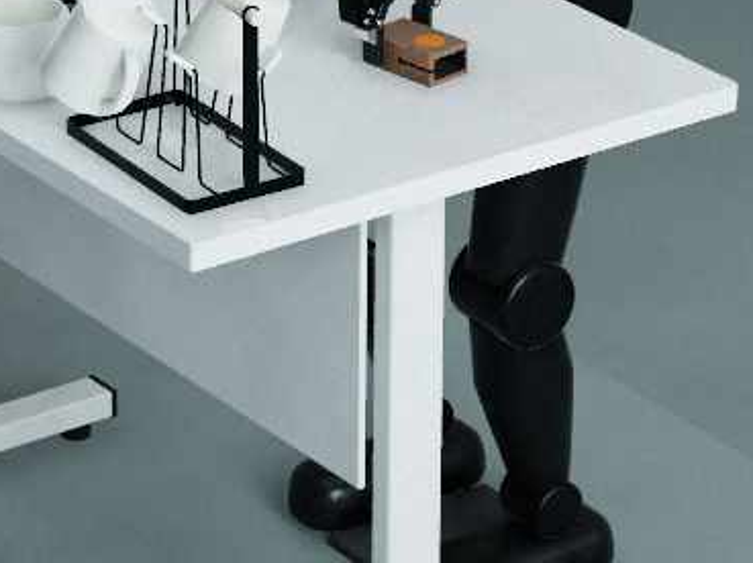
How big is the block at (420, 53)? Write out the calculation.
True span ~ 8.1 cm
Edge pixels: (384, 40), (467, 71)
Span in pixels = sqrt((467 - 384)**2 + (71 - 40)**2) = 89 px
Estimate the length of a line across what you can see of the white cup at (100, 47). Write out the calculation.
True span ~ 7.8 cm
Edge pixels: (61, 28), (142, 68)
Span in pixels = sqrt((142 - 61)**2 + (68 - 28)**2) = 90 px
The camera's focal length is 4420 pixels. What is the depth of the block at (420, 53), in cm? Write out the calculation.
Depth = focal length * true span / span in pixels = 4420 * 8.1 / 89 = 402.3 cm
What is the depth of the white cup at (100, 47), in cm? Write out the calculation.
Depth = focal length * true span / span in pixels = 4420 * 7.8 / 90 = 383.1 cm
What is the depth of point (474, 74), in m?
4.042
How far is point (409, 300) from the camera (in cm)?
396.8
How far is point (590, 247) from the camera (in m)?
5.485
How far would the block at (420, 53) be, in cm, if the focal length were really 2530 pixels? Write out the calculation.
Depth = focal length * true span / span in pixels = 2530 * 8.1 / 89 = 230.3 cm
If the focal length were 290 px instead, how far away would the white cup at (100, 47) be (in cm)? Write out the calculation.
Depth = focal length * true span / span in pixels = 290 * 7.8 / 90 = 25.1 cm
